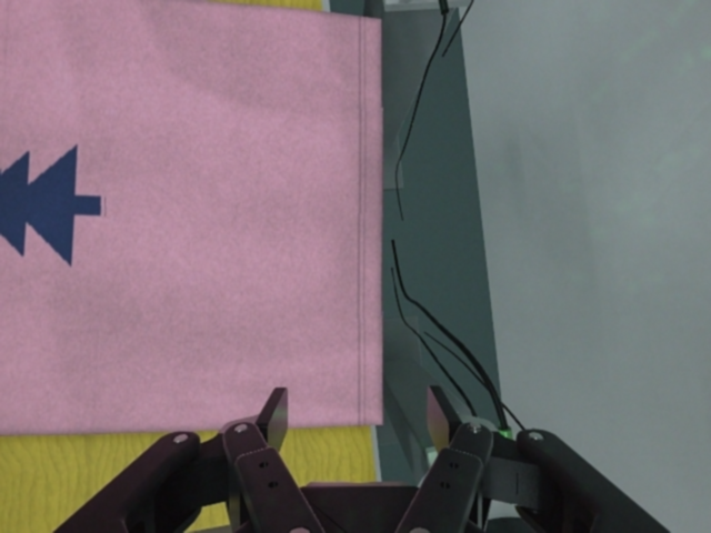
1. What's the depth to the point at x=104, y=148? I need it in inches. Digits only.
9.8
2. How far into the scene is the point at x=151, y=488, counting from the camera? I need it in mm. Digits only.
94
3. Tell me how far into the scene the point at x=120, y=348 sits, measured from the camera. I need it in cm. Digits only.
24.5
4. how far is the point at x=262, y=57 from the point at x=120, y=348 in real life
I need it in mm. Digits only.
242
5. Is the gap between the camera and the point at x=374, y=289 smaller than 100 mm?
no
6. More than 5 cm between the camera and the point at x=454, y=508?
yes
